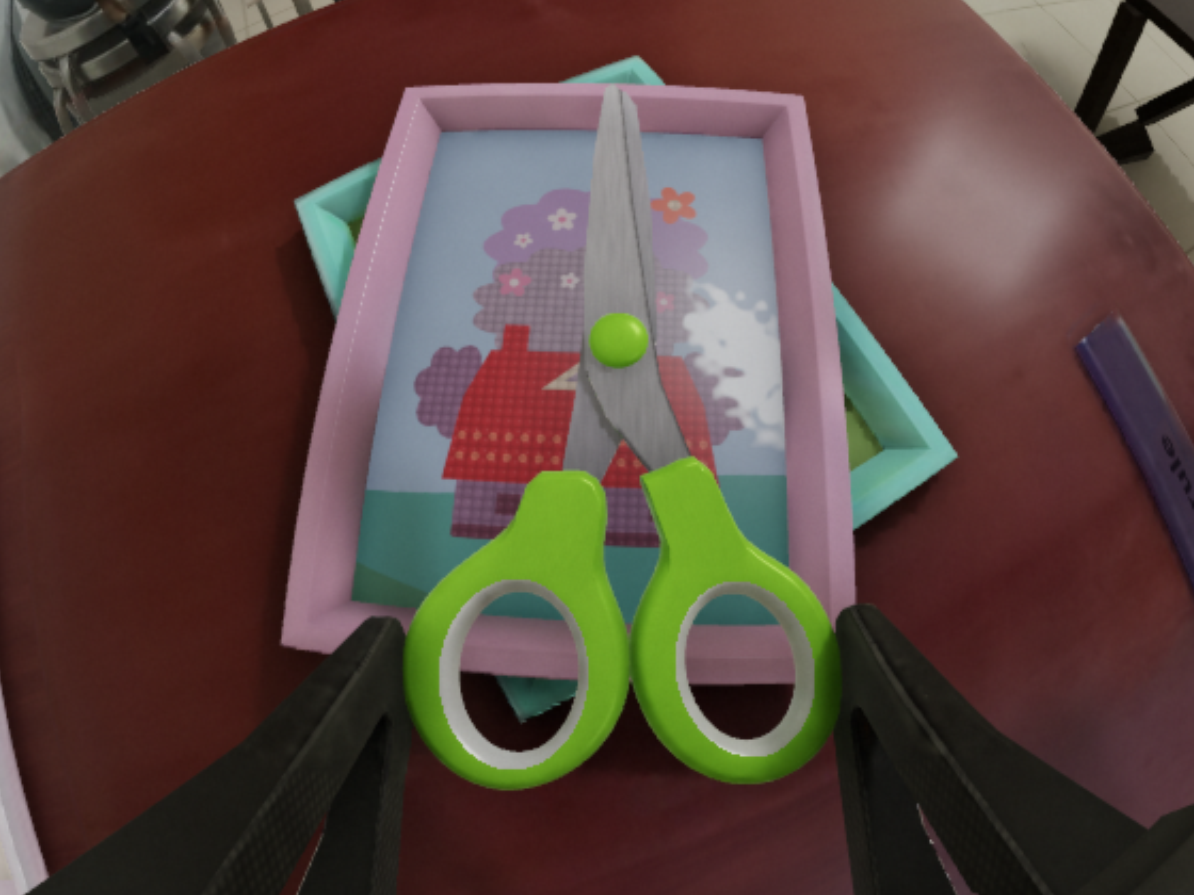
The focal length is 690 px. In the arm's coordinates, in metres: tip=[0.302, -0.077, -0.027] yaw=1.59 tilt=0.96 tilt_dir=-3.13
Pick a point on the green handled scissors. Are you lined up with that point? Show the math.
Green handled scissors: at (700, 540)
Where the gripper would land if lowered vertically: (620, 643)
Error right in the picture ≈ 0.012 m
Error up in the picture ≈ 0.015 m
Picture right, in the arm's axes = (cos(yaw), sin(yaw)) = (cos(1.59), sin(1.59)) = (-0.019, 1.000)
Picture up, in the arm's axes = (-sin(yaw), cos(yaw)) = (-1.000, -0.019)
Move = error right × picture right + error up × picture up = 0.012 × (-0.019, 1.000) + 0.015 × (-1.000, -0.019) = (-0.015, 0.012) m
Goal = tip + move = (0.302, -0.077) + (-0.015, 0.012) = (0.287, -0.065) m
Length of the move = √((-0.015)² + 0.012²) = 0.019 m
Lined up (within 0.02 m)? 0.019 < 0.02, so yes
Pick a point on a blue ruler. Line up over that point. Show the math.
Blue ruler: at (1180, 497)
Where the gripper would land if lowered vertically: (620, 643)
Error right in the picture ≈ 0.194 m
Error up in the picture ≈ 0.030 m
Picture right, in the arm's axes = (cos(yaw), sin(yaw)) = (cos(1.59), sin(1.59)) = (-0.019, 1.000)
Picture up, in the arm's axes = (-sin(yaw), cos(yaw)) = (-1.000, -0.019)
Move = error right × picture right + error up × picture up = 0.194 × (-0.019, 1.000) + 0.030 × (-1.000, -0.019) = (-0.034, 0.193) m
Goal = tip + move = (0.302, -0.077) + (-0.034, 0.193) = (0.268, 0.116) m
Length of the move = √((-0.034)² + 0.193²) = 0.196 m
Lined up to begin with (within 0.02 m)? 0.196 ≥ 0.02, so no
